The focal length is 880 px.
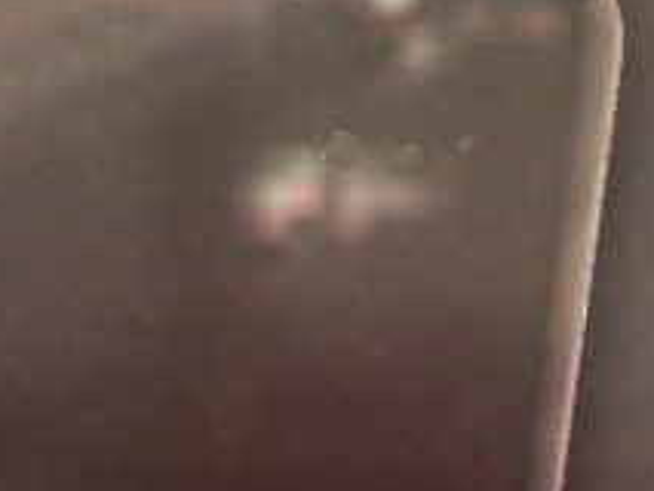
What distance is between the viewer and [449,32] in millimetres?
94

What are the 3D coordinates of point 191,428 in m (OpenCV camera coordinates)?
(-0.016, 0.022, 0.101)

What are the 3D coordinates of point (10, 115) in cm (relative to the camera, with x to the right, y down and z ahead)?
(-3.3, -1.4, 9.0)

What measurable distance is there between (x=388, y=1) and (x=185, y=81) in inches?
0.87

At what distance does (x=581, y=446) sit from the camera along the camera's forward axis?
4.59 inches

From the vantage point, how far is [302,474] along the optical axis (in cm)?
10.4

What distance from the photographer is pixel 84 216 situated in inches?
3.69

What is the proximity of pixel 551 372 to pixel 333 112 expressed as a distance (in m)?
0.040

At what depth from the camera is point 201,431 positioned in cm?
10.2

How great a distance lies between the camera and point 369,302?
0.328 feet

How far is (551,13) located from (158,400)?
0.059 m

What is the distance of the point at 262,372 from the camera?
101mm

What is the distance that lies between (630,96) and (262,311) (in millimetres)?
48

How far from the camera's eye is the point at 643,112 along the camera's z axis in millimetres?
107

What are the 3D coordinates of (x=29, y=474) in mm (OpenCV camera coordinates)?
(-36, 27, 100)

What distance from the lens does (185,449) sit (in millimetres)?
102
